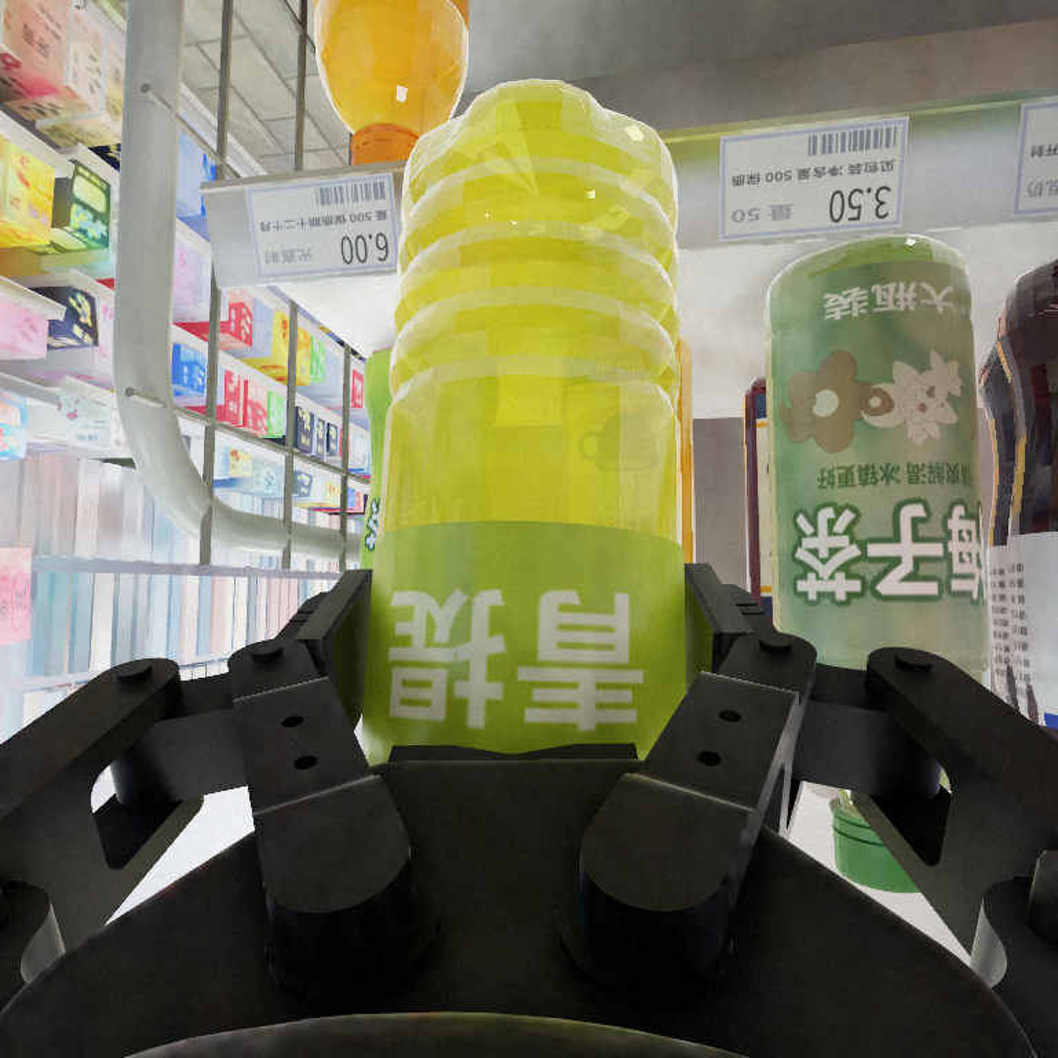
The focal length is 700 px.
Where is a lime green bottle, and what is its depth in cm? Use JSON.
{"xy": [480, 550], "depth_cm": 11.7}
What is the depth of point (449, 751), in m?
0.088
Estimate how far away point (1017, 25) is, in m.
0.449
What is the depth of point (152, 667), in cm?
10.7
